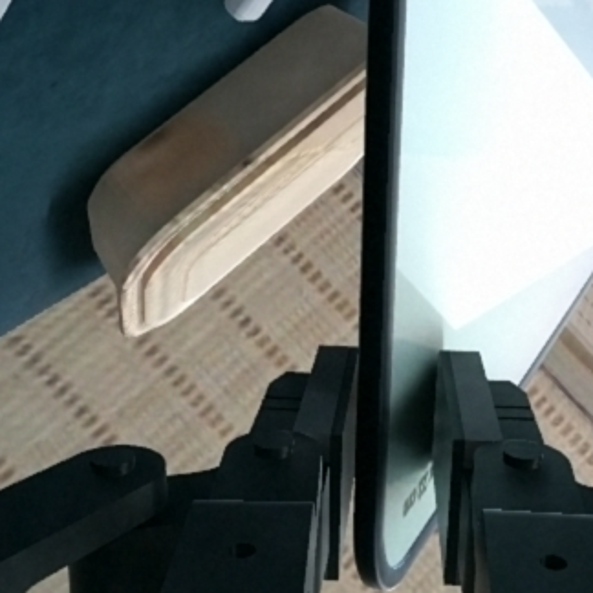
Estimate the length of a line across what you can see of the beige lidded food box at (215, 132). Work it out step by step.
Actual span: about 15.2 cm
Opposite edges: (93, 245), (347, 12)
Span in the image = sqrt((347 - 93)^2 + (245 - 12)^2) = 345 px
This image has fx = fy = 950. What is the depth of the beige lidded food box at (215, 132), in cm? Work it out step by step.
Distance = focal length * actual span / span in the image = 950 * 15.2 / 345 = 41.9 cm
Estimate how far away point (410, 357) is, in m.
0.14
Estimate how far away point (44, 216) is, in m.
0.38
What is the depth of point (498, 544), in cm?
8.9
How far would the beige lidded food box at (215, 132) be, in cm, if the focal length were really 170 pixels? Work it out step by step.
Distance = focal length * actual span / span in the image = 170 * 15.2 / 345 = 7.5 cm
